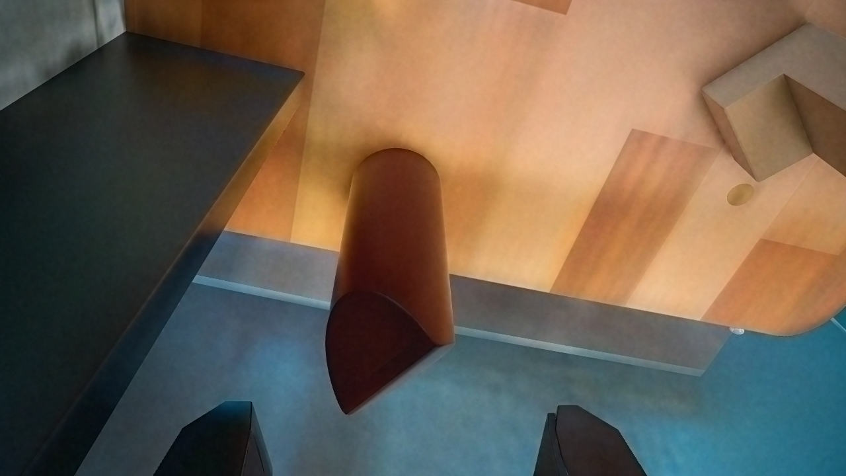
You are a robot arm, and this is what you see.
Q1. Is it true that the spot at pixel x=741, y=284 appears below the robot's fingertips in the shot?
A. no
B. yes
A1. A. no

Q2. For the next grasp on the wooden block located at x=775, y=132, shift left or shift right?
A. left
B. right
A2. B. right

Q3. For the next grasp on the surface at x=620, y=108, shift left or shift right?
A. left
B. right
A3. B. right

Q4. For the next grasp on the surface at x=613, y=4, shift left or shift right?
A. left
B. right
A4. B. right

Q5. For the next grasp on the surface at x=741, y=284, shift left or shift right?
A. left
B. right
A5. B. right

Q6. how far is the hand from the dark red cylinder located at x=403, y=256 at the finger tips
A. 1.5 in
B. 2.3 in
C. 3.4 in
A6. A. 1.5 in

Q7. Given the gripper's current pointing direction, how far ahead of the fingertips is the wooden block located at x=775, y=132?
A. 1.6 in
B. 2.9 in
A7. B. 2.9 in

